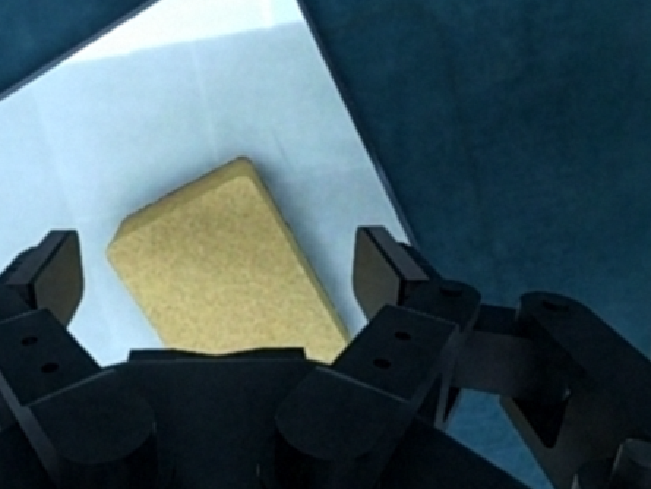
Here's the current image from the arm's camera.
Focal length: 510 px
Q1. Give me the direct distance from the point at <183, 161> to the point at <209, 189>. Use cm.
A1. 3.0

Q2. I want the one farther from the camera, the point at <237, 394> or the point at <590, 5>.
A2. point at <590, 5>

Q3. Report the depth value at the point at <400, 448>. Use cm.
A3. 7.2

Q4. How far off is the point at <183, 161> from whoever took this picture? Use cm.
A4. 21.1

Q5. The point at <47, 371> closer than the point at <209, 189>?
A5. yes

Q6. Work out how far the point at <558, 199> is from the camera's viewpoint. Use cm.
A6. 25.9

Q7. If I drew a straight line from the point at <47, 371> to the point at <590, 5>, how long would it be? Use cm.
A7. 24.1

